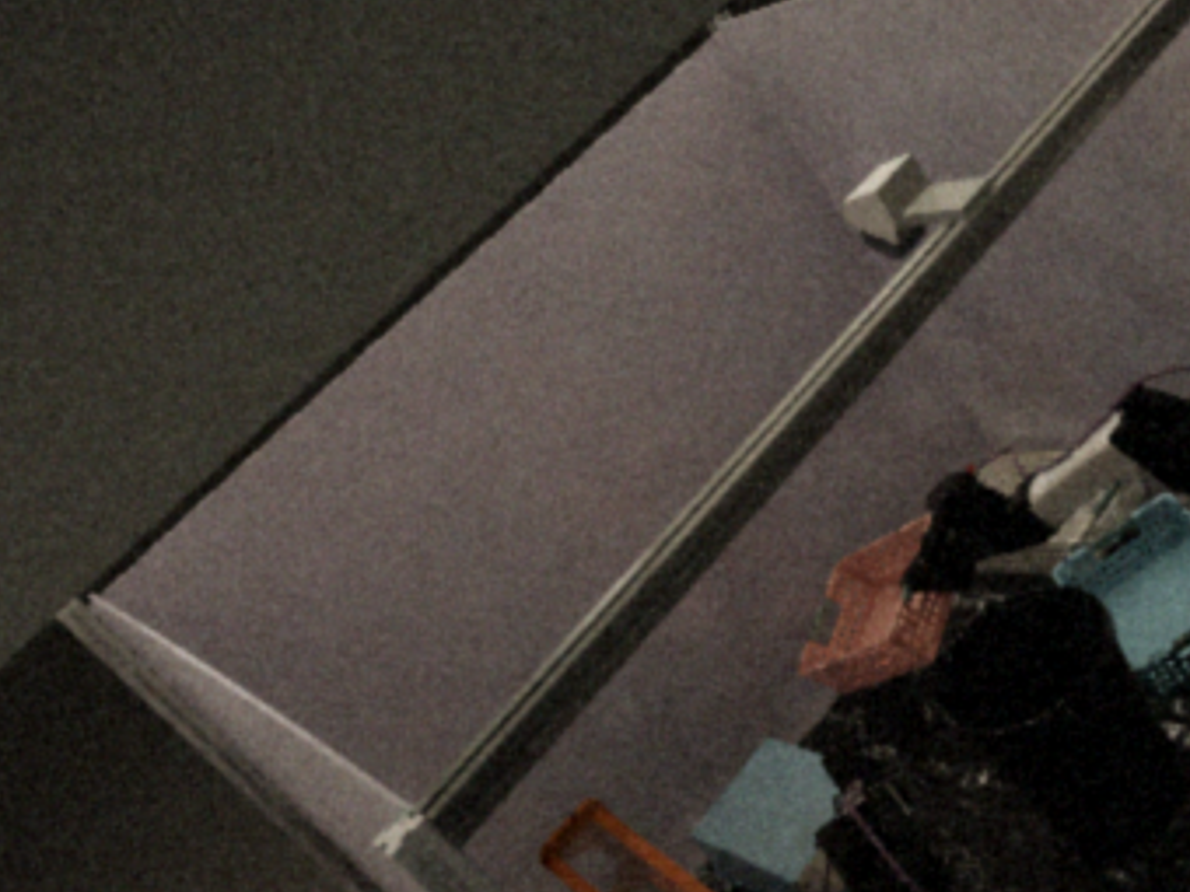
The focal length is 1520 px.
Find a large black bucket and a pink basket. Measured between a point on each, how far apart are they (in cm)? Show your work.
Large black bucket: pixel (1051, 641), depth ≈ 194.3 cm
Pink basket: pixel (887, 652), depth ≈ 212.2 cm
Gap in the image plane ≈ 19.9 cm
Depth gap = 212.2 - 194.3 = 17.9 cm
Straight-line distance = √(gap in the image plane² + depth gap²) = √(19.9² + 17.9²) = 26.8 cm
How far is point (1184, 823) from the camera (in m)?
1.86
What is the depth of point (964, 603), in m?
2.45
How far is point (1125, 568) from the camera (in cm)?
228.5
